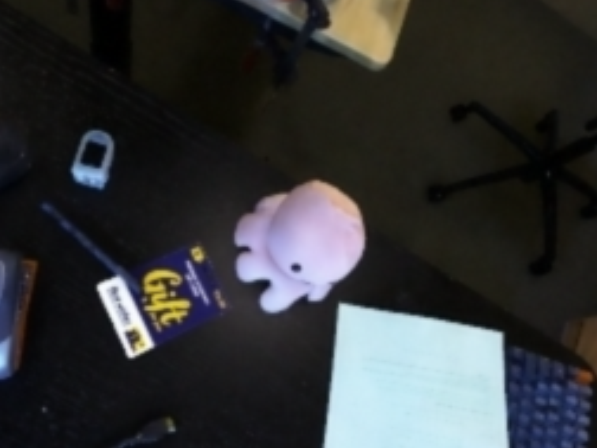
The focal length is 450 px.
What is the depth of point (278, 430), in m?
0.53
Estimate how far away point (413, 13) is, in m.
1.77
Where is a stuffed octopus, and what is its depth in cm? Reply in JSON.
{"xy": [287, 226], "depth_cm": 48.4}
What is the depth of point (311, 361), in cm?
56.1
